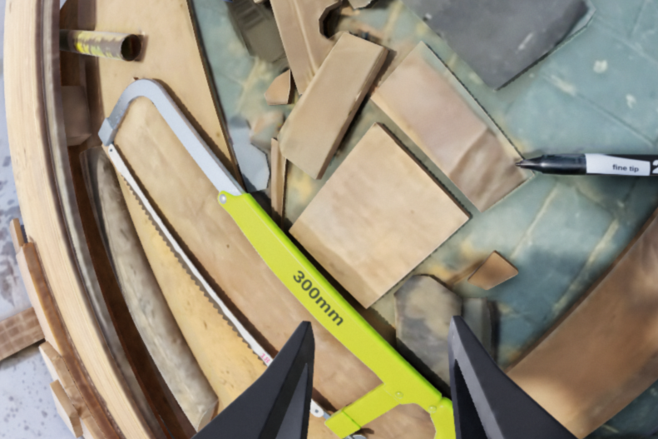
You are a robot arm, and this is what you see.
Depth to the wood offcut at (327, 94), please.
A. 0.23 metres
B. 0.83 metres
C. 1.58 metres
D. 0.44 metres
A
Tell me the distance from the viewpoint to the tan wood offcut at (370, 190).
A. 0.11 metres
B. 0.24 metres
C. 0.49 metres
B
What is the current distance between the fingertips and the large broken brown board at (629, 341)?
A. 0.18 metres
B. 0.36 metres
A
Would the gripper still be short of the yellow green hacksaw at (255, 220) after advancing 0.09 metres in the direction it points?
A. No
B. Yes
B
